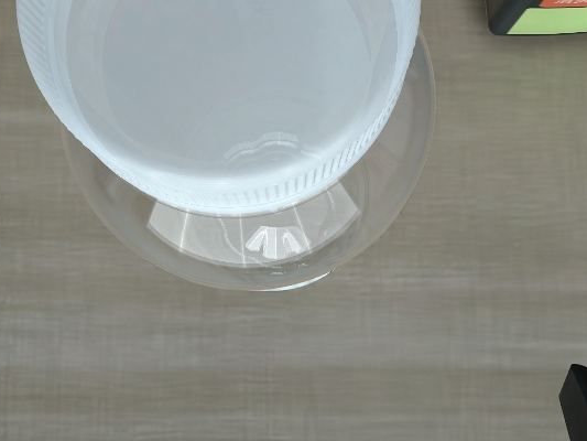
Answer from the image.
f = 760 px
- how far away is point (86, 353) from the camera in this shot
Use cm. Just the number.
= 26
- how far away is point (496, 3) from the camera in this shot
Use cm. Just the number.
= 25
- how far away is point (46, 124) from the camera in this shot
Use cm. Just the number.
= 27
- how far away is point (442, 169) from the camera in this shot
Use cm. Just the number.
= 27
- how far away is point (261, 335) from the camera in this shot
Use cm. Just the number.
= 26
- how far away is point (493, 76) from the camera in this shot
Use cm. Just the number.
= 27
